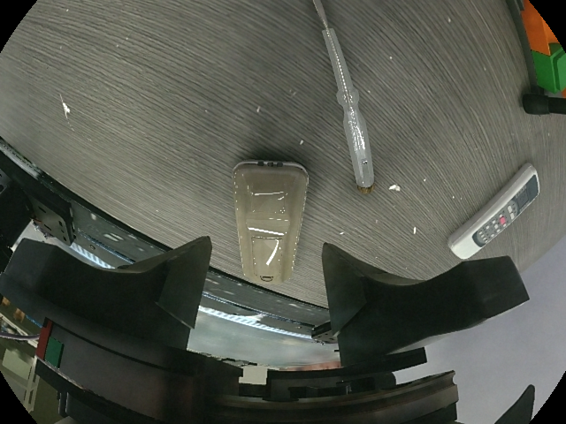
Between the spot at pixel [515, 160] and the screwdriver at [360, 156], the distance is 176 mm.
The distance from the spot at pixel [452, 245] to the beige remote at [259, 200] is 206 mm.
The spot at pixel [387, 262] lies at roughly 229 mm from the camera.
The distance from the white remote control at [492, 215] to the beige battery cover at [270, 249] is 222 mm.
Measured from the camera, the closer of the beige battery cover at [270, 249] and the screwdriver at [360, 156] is the screwdriver.
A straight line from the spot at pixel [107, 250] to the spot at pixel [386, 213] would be 324 mm long.
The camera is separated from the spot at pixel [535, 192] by 129 mm.
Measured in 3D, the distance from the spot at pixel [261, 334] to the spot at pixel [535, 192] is 495 mm.
